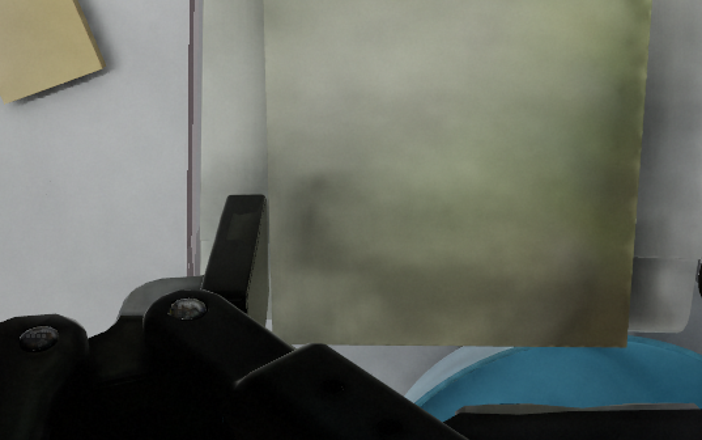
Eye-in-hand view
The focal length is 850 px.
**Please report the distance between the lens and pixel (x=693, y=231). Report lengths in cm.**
19.1cm.

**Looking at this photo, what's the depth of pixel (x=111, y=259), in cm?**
33.5cm.

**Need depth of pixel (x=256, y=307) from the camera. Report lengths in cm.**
13.9cm.

